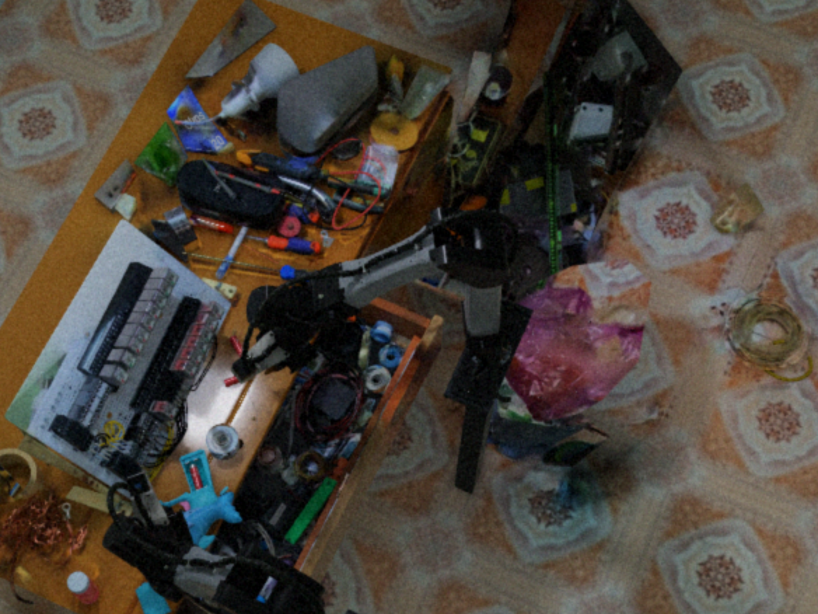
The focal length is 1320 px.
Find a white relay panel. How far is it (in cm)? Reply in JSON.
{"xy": [97, 391], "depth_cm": 211.2}
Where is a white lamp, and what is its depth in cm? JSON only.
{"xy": [247, 89], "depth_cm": 241.5}
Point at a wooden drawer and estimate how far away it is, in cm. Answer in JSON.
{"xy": [357, 466], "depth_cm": 228.4}
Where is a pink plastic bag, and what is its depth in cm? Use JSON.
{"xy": [573, 318], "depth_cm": 276.8}
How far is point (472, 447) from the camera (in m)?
2.710
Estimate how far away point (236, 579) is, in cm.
176.6
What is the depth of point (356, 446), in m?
2.348
